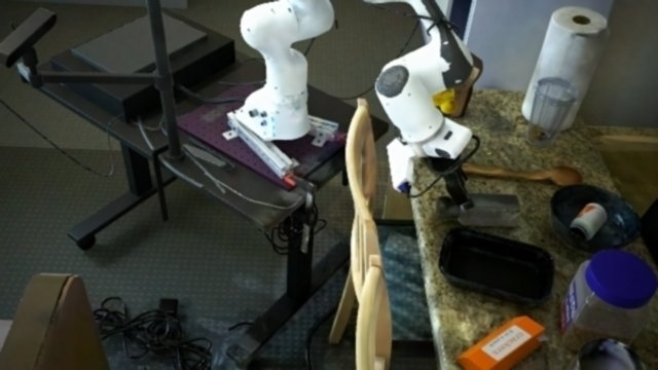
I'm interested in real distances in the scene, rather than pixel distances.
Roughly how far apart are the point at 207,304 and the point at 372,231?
1283mm

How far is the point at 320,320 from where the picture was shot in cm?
236.3

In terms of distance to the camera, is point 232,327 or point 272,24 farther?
point 232,327

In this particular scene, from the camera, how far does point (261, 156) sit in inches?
72.49

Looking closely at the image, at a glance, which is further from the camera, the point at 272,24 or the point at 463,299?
the point at 272,24

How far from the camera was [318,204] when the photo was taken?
2815 mm

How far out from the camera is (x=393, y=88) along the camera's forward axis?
1164mm

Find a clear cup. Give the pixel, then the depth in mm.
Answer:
(557,100), 1499 mm

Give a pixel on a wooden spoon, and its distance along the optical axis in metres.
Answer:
(560,176), 1.526 metres

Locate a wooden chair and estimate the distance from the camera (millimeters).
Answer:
(374, 288), 1173 millimeters

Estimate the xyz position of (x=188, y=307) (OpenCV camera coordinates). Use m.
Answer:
(-0.519, 0.454, 2.371)

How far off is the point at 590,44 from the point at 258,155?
0.925 m

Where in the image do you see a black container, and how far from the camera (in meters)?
[518,268], 1.312 meters

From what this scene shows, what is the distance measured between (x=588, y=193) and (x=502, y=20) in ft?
5.320

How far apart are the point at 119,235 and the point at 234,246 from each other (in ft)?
1.549

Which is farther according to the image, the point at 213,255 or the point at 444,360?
the point at 213,255

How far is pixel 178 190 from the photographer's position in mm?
2827

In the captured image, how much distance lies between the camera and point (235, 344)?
214.0 cm

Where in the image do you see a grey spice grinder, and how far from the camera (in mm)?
(504,207), 1370 mm

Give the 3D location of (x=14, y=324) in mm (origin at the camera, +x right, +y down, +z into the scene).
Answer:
(-721, 320, 1472)

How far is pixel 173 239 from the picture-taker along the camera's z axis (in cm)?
261.2

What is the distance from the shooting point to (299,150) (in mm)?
1887
